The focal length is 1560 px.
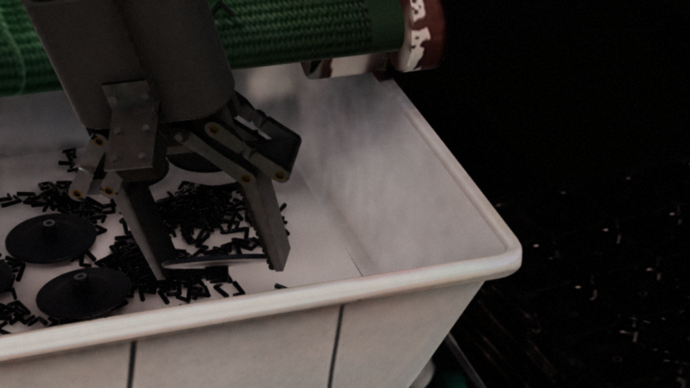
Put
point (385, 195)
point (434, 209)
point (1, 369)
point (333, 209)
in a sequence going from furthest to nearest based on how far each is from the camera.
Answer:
point (333, 209), point (385, 195), point (434, 209), point (1, 369)

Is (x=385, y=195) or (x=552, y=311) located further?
(x=552, y=311)

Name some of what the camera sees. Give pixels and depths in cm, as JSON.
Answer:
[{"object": "black disc", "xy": [213, 275], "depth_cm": 88.8}]

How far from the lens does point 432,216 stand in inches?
39.54

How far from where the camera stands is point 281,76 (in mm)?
1245

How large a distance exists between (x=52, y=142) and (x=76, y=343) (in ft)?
1.385

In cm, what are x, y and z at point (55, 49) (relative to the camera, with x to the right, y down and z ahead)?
(-14.8, -7.4, 79.7)

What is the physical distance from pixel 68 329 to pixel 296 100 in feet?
1.458

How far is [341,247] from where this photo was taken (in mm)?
1115

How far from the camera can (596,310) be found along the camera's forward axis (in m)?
1.396

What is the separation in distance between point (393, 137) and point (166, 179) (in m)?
0.210

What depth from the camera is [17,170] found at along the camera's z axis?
119.3cm

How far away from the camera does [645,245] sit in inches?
58.73

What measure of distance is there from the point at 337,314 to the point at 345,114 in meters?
0.283

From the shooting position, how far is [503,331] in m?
1.412

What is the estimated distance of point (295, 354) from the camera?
2.954ft

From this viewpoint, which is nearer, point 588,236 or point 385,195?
point 385,195

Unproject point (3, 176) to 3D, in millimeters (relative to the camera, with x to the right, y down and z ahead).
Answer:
(-260, -14, 1186)
